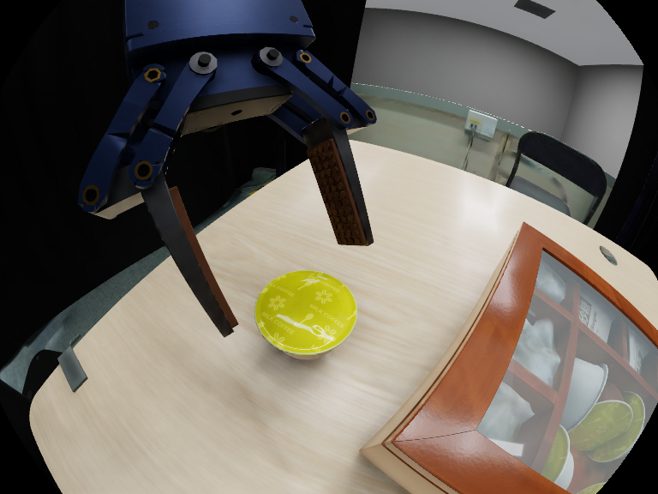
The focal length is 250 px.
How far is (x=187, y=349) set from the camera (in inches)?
5.28

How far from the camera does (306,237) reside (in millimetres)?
224

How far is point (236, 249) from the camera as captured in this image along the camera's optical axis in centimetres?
20.8

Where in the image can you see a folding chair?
[587, 169]

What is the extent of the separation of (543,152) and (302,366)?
44.11 inches

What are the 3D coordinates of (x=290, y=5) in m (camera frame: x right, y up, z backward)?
(-0.018, 0.111, -0.076)

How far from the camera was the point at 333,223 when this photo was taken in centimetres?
13.1

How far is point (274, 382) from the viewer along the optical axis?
0.126 m

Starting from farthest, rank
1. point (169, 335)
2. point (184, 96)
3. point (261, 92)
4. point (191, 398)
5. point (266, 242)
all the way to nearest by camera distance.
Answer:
point (266, 242) > point (169, 335) > point (191, 398) > point (261, 92) > point (184, 96)

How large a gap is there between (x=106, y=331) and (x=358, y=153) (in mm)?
410

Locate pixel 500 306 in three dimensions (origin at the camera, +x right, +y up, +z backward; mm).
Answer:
(83, -29, -99)

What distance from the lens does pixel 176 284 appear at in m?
0.173

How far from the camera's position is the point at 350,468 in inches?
3.57

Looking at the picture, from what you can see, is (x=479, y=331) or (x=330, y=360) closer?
(x=479, y=331)

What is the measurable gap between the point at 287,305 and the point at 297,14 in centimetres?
14.4

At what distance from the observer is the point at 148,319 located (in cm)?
14.5

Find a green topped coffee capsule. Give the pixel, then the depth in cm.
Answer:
(297, 304), 12.5 cm

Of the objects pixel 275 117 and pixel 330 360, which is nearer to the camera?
pixel 275 117
